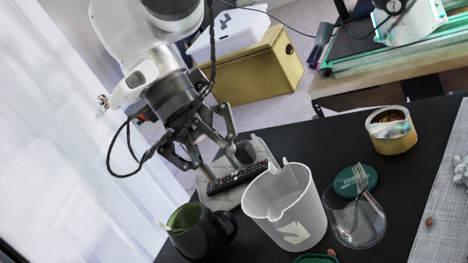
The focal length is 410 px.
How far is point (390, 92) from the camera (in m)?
1.130
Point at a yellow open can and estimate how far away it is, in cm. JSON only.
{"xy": [395, 132], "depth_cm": 77.4}
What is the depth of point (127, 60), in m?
0.628
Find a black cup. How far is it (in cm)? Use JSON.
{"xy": [194, 217], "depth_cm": 87.5}
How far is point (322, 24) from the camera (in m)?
1.382
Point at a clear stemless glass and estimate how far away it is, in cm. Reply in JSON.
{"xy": [339, 203], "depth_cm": 70.6}
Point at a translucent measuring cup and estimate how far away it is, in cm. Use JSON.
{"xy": [308, 213], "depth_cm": 69.3}
